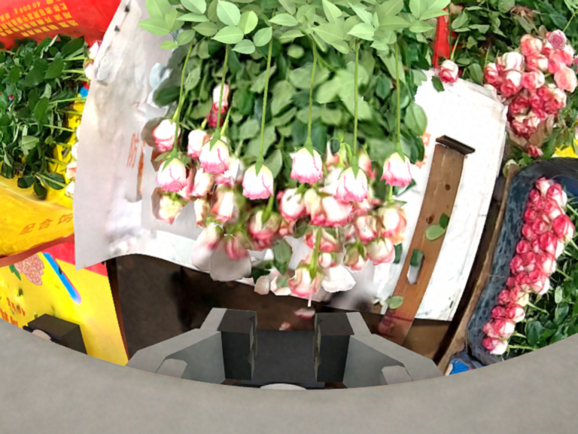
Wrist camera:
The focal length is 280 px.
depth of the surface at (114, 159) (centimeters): 44
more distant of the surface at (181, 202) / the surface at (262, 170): surface at (181, 202)
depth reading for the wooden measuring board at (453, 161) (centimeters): 53
